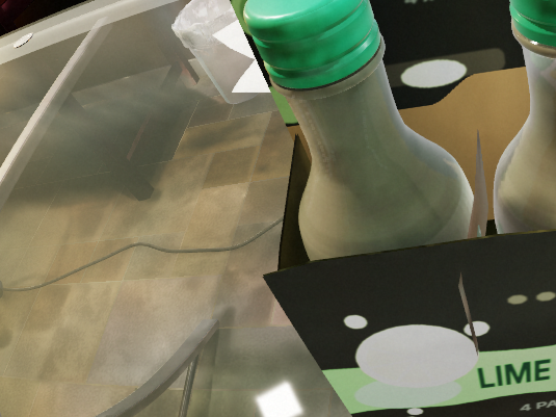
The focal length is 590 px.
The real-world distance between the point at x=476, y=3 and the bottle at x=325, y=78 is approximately 48 millimeters.
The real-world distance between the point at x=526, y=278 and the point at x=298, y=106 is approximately 65 millimeters.
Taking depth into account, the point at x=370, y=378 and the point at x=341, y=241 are 54 millimeters apart.
